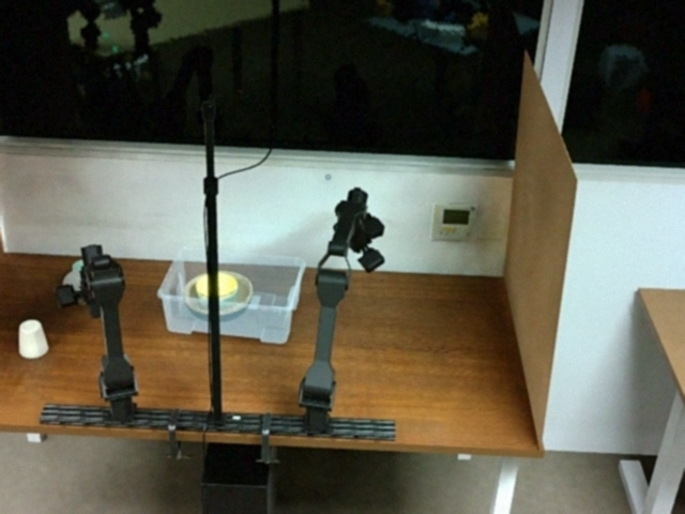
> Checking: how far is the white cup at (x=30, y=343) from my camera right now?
8.8ft
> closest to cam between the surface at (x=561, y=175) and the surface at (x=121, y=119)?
the surface at (x=561, y=175)
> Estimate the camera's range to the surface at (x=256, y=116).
9.6ft
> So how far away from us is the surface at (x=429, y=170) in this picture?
9.7ft
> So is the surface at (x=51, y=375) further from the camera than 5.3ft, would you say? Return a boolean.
true
